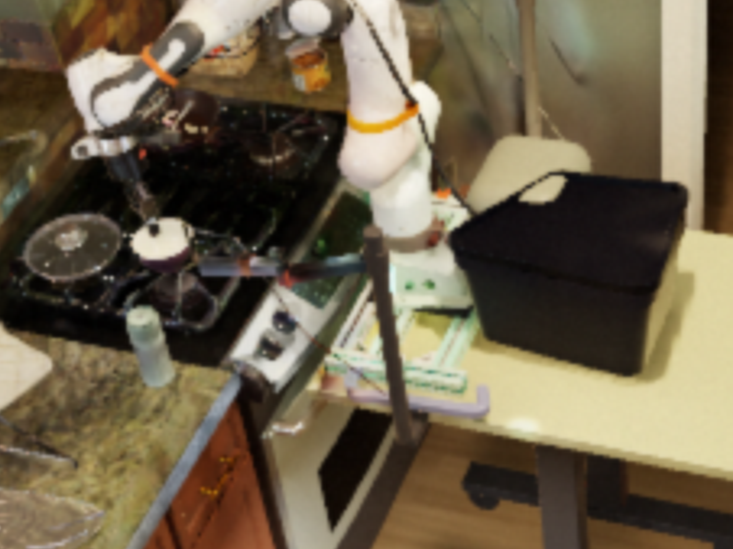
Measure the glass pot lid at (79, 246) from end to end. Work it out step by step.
Physical span: about 18.4 cm
Endpoints: (26, 246), (119, 246)
Span in the image = 119 - 26 = 93 px
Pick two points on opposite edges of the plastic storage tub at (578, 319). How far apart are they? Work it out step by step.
Physical span: about 35.9 cm
Endpoints: (480, 329), (670, 291)
Span in the image = sqrt((670 - 480)^2 + (329 - 291)^2) = 194 px
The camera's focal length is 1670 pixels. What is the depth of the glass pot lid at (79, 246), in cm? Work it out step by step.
Depth = focal length * physical span / span in the image = 1670 * 18.4 / 93 = 330.4 cm
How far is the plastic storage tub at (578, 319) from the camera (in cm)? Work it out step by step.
Depth = focal length * physical span / span in the image = 1670 * 35.9 / 194 = 309.0 cm
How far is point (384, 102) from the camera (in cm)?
289.0
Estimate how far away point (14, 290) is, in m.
3.218
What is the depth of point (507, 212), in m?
3.048
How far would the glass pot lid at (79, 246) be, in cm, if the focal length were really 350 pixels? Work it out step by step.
Depth = focal length * physical span / span in the image = 350 * 18.4 / 93 = 69.2 cm
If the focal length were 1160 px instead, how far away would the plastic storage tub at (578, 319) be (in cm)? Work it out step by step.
Depth = focal length * physical span / span in the image = 1160 * 35.9 / 194 = 214.7 cm
